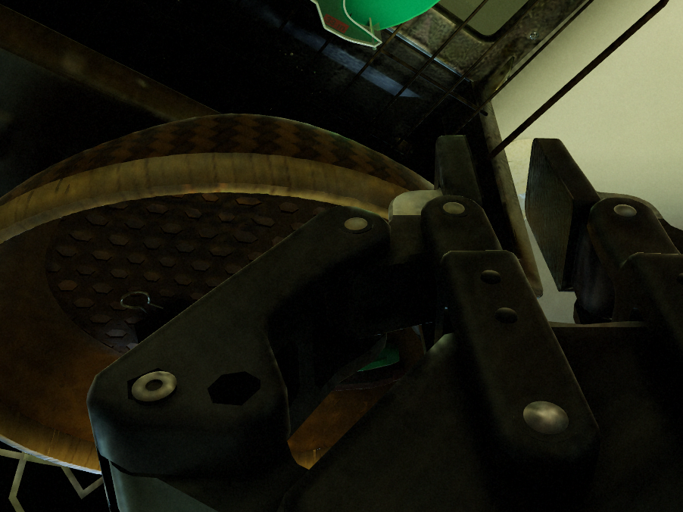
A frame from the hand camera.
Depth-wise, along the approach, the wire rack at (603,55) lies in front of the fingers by 0.23 m.
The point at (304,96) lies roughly 0.33 m from the fingertips.
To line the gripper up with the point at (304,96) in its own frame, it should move 0.08 m to the left and 0.08 m down.
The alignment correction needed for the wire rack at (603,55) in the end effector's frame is 0.10 m to the right and 0.03 m down.
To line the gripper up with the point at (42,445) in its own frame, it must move 0.19 m down.
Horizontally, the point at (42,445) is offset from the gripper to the left.
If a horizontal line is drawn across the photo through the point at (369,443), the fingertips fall above it.
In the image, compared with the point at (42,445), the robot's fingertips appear higher.
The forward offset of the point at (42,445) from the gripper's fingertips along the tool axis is 0.10 m.
